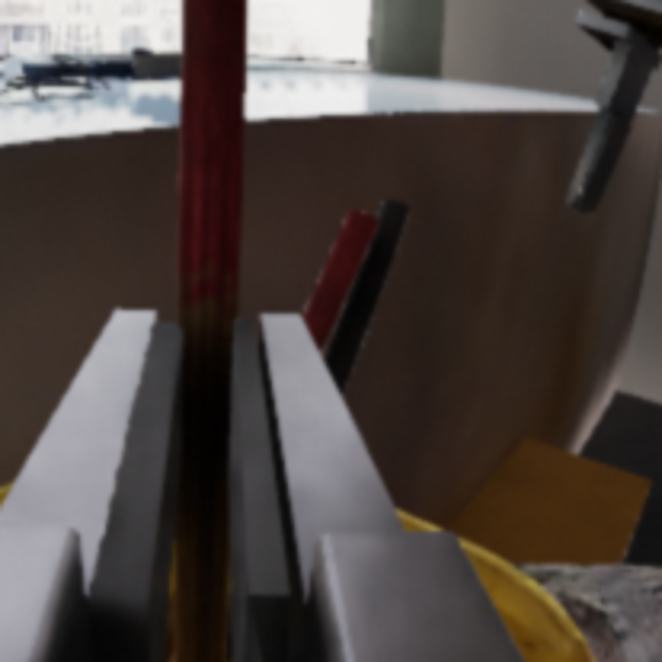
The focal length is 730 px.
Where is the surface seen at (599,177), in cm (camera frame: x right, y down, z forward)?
(11.5, -6.3, 29.0)

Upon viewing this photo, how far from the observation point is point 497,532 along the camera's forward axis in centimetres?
93.3

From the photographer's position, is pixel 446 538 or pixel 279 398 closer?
pixel 446 538

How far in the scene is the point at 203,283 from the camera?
68 millimetres

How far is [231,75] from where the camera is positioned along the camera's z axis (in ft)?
0.21

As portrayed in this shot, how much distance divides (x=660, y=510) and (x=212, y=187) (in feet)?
6.38

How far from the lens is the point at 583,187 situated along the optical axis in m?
0.29

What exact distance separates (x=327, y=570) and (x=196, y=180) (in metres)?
0.05

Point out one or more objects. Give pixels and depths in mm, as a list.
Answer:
- red end wooden chopstick [206,535]: 73 mm

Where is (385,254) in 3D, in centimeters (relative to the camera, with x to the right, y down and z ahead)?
(1.2, -1.6, 15.4)

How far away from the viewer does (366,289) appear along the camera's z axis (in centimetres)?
15.1

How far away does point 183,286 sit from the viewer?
0.07 m

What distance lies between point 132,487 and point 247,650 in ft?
0.04

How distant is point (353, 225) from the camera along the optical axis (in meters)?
0.14

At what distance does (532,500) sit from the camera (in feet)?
3.32
